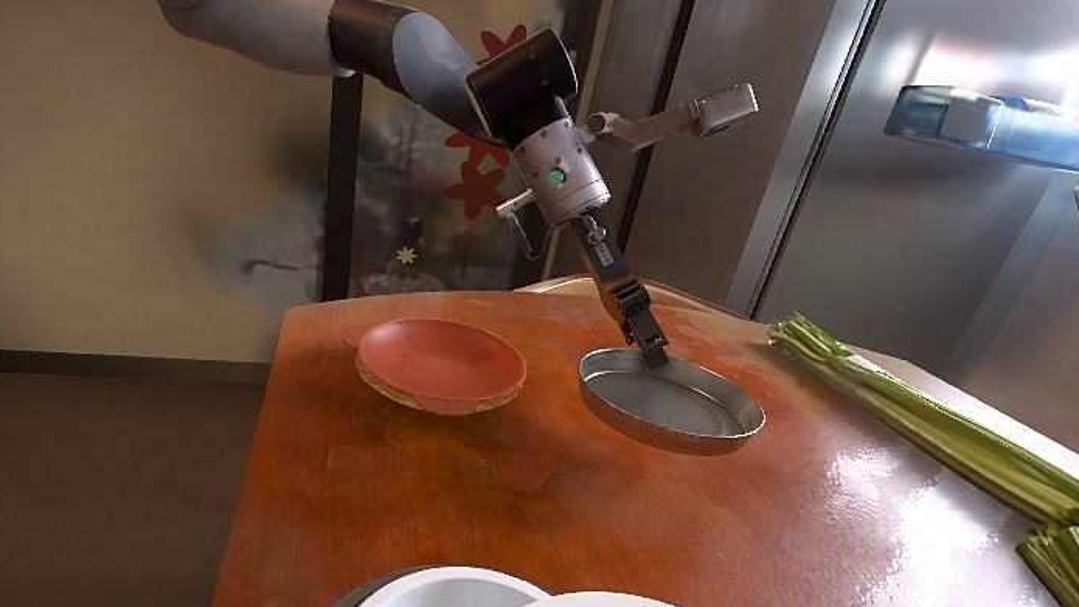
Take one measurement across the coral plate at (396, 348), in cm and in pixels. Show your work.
Actual size ≈ 15.8 cm
Edges: (355, 367), (525, 367)
Size in the image = 525 − 355 = 170 px
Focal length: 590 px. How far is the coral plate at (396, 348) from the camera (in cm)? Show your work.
Distance from the camera = focal length × actual size ÷ size in the image = 590 × 15.8 ÷ 170 = 54.8 cm
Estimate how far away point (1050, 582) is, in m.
0.416
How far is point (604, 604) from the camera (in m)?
0.172
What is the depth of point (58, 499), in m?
1.363
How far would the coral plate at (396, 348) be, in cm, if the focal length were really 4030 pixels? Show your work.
Distance from the camera = focal length × actual size ÷ size in the image = 4030 × 15.8 ÷ 170 = 374.6 cm
